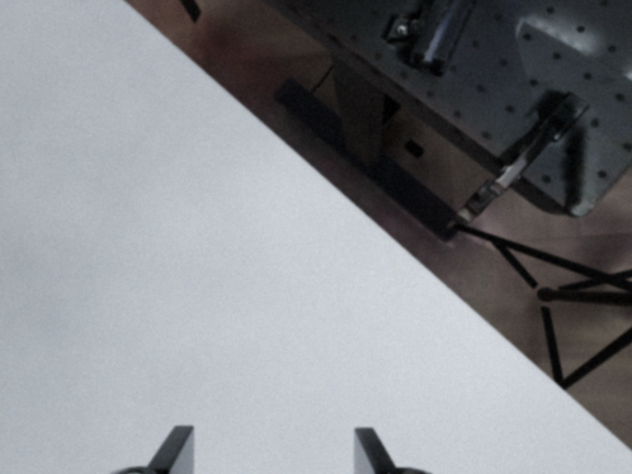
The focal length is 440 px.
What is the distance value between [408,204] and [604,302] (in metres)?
0.467

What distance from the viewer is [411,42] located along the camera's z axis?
0.391 m

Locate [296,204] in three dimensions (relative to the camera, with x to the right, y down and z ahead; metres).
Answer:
(-0.024, -0.036, 0.469)

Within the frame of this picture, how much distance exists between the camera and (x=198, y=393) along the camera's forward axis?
0.463 meters

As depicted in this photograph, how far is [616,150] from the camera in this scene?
37.8cm

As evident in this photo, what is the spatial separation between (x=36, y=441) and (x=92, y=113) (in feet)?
1.249

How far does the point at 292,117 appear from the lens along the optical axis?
1.248 meters

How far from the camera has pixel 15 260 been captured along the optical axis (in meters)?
0.508

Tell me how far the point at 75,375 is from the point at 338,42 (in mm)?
452

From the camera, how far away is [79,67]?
1.715 ft

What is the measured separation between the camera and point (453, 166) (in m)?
1.181

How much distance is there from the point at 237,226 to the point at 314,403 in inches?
7.73

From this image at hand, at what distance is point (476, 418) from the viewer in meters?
0.427

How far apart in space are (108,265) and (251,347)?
0.191 m

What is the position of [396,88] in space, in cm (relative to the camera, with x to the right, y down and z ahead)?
(7.2, -14.1, 41.5)

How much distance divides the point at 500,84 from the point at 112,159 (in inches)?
16.44

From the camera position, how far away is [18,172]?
51.9 centimetres

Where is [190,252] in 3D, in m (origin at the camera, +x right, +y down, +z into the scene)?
(-0.140, 0.015, 0.479)
